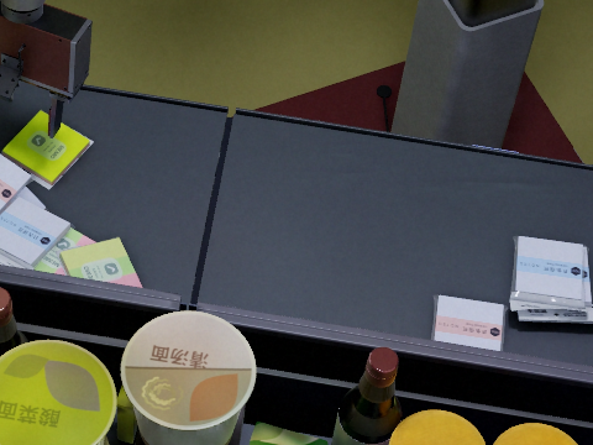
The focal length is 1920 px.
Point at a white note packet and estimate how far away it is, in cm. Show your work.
Pixel: (555, 288)
Endpoints: (512, 273), (584, 274)
Apparent size = √((584 - 512)² + (274 - 273)²) = 72 px
Real size ≈ 8.4 cm
Distance from the camera = focal length · real size / apparent size = 1920 · 8.4 / 72 = 224.0 cm
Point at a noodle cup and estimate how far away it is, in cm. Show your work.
Pixel: (200, 360)
Endpoints: (121, 378), (255, 378)
Apparent size = 255 - 121 = 134 px
Real size ≈ 13.9 cm
Distance from the camera = focal length · real size / apparent size = 1920 · 13.9 / 134 = 199.2 cm
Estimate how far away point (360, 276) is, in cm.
229.0
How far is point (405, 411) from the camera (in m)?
2.110
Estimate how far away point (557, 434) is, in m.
2.032
